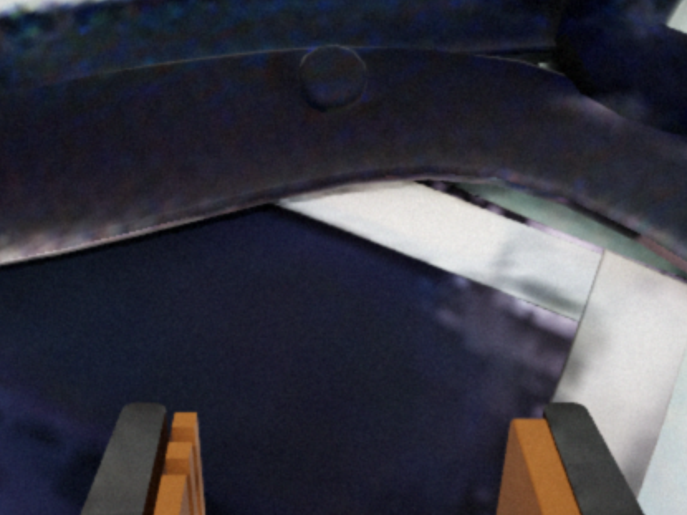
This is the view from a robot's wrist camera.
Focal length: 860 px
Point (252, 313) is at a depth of 4.5 in.
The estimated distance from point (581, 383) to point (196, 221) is 2.2 in.
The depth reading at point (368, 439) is 4.3 in.
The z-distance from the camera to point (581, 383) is 4.4 in.
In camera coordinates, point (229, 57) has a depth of 4.7 in.
